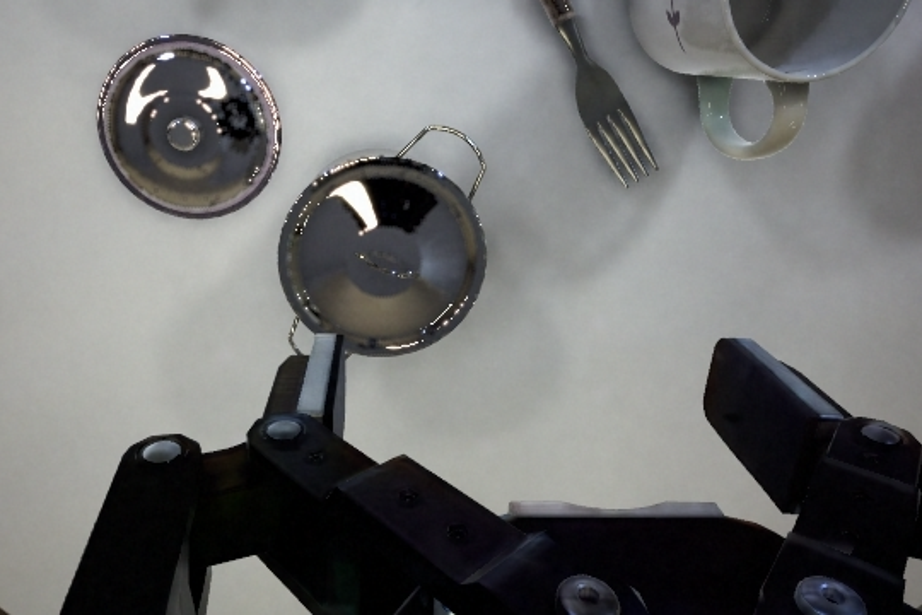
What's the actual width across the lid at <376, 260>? About 10.0 centimetres
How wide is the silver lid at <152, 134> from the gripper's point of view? About 9.5 centimetres
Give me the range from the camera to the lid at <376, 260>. About 32.3 centimetres
